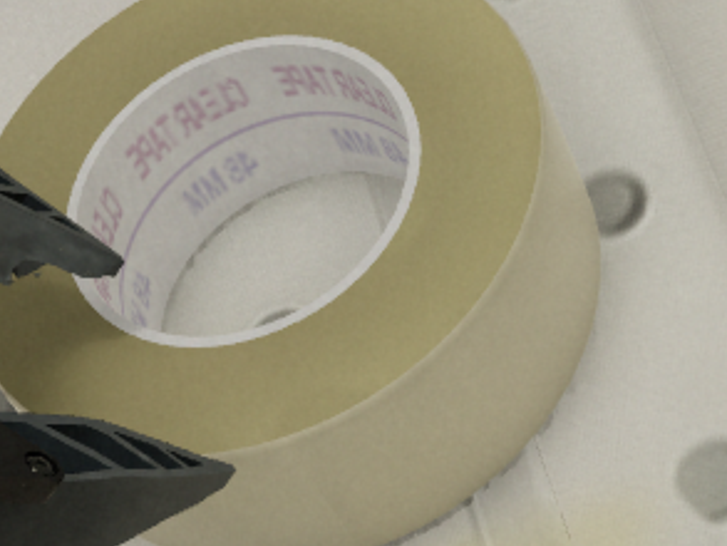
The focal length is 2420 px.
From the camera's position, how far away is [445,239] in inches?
19.34

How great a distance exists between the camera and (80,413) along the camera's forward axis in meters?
0.496

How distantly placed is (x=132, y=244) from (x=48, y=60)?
0.316 feet

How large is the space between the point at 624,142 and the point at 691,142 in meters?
0.015

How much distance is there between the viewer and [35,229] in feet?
1.517

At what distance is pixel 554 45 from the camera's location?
574mm

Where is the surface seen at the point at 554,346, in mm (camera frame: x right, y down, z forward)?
(40, 15, 509)

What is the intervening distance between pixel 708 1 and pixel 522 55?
0.198 ft

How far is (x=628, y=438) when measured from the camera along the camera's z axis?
510 mm

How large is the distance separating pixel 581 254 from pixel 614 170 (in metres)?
0.038

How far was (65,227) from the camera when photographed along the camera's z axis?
46.7 centimetres

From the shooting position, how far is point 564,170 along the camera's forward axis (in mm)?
511

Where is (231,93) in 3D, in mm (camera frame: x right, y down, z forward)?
(-30, -41, 550)

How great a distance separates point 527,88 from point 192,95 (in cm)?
8.3

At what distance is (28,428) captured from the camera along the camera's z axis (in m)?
0.402

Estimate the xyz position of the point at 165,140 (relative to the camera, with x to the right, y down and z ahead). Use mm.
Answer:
(-45, -30, 551)

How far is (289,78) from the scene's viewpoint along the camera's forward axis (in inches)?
21.51
